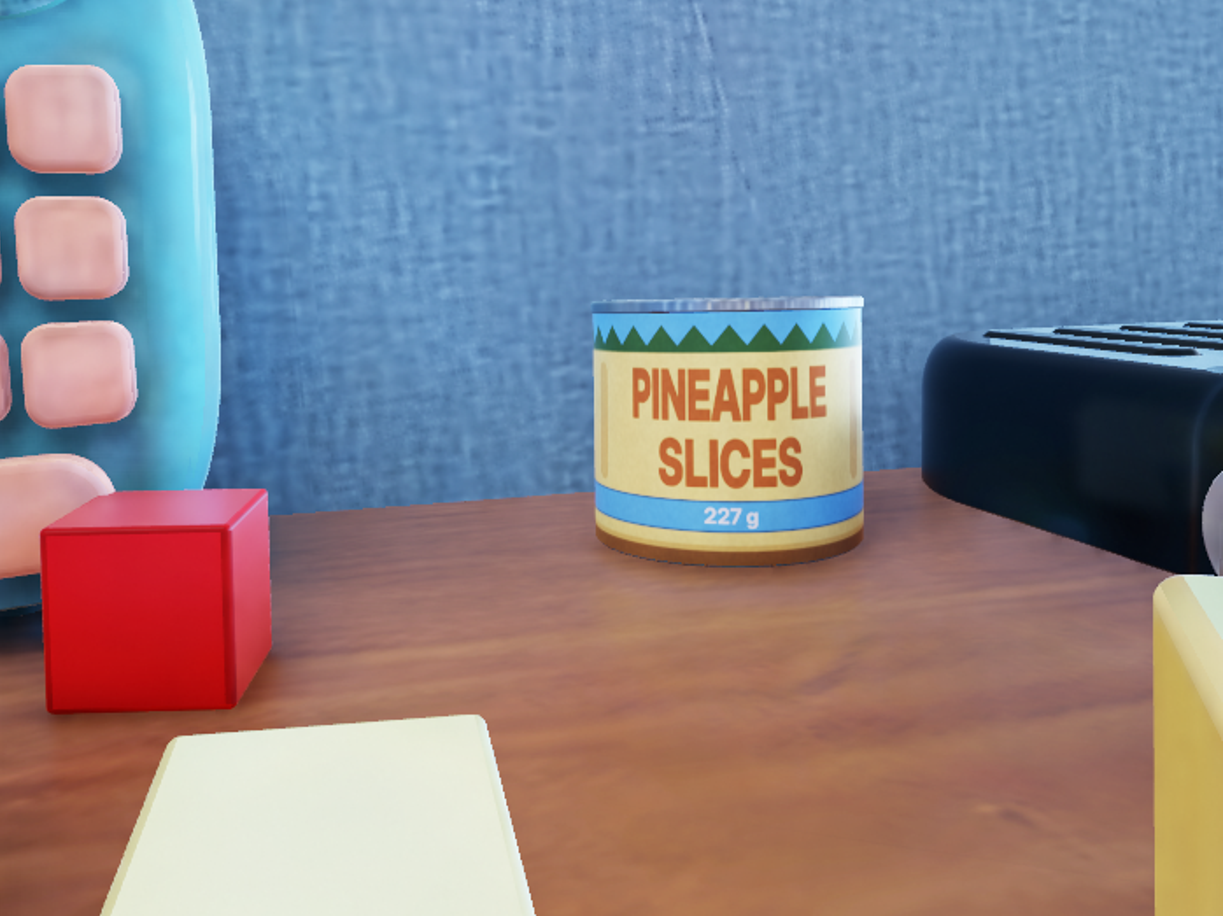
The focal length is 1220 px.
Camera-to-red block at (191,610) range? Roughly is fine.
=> around 7 inches
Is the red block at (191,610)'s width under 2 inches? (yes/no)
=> yes
